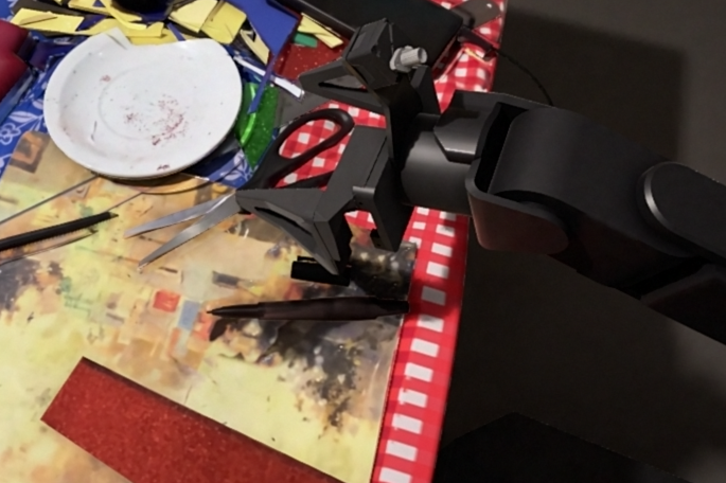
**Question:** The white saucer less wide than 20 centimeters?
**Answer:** Yes.

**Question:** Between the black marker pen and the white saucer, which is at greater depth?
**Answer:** It would be the white saucer.

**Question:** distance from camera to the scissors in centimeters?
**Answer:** I'd say 57.0 centimeters.

